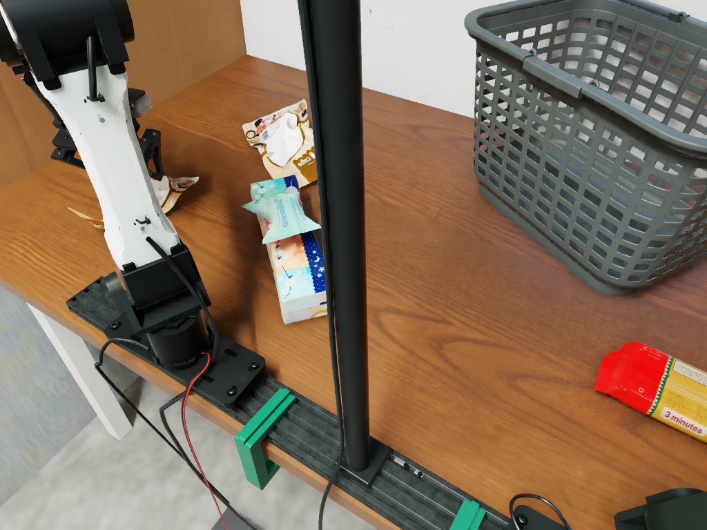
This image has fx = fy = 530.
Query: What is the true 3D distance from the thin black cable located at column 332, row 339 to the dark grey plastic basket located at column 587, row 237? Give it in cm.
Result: approximately 47.2 centimeters
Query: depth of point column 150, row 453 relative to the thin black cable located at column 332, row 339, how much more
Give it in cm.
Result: approximately 97.3 centimeters
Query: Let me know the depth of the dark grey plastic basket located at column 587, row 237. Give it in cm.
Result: approximately 71.1 centimeters
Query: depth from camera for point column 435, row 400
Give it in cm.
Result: approximately 62.7 centimeters
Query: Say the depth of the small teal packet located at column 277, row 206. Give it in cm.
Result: approximately 72.4 centimeters
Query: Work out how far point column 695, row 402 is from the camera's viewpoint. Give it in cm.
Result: approximately 58.8 centimeters
